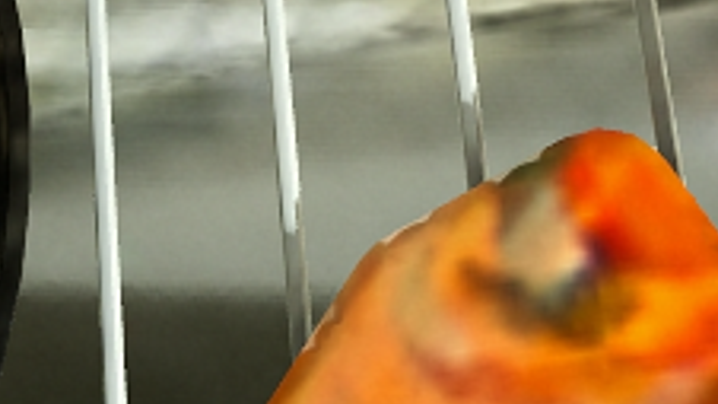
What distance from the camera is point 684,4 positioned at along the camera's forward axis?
2.078 feet

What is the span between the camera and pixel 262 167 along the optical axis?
2.287 feet

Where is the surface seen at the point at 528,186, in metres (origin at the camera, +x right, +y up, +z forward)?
(0.021, 0.002, 0.302)

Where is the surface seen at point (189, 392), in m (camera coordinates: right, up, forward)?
(-0.061, -0.069, 0.854)

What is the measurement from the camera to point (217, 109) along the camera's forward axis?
2.174ft

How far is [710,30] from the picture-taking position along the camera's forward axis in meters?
0.647

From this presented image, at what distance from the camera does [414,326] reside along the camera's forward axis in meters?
0.294

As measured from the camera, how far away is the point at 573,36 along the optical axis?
25.33 inches

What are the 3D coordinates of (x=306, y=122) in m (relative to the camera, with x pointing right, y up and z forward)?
(-0.015, 0.022, 0.674)

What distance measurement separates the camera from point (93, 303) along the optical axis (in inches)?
30.54

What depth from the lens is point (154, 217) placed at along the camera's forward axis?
0.721 m

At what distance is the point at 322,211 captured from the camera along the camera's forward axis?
72.8 centimetres
